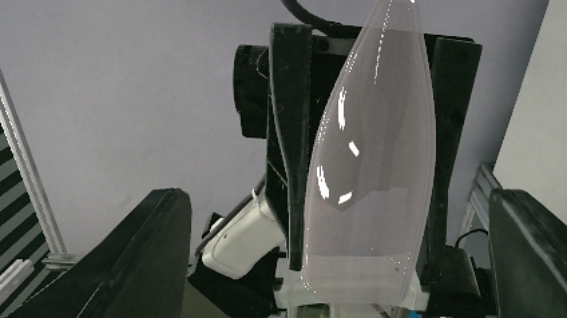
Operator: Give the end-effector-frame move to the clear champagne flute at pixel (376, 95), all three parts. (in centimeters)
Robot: right: 1 cm, up: 2 cm, forward: 5 cm
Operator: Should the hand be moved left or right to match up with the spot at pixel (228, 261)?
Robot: left
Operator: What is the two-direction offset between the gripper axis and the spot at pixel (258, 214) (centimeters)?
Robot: left: 7 cm, down: 17 cm
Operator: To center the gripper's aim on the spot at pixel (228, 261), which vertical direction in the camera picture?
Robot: down
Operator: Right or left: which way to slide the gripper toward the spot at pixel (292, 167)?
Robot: left
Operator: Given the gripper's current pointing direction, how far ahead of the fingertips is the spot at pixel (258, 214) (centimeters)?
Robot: 24 cm
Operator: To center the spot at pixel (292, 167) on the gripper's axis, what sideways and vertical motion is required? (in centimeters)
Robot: left: 2 cm, down: 2 cm
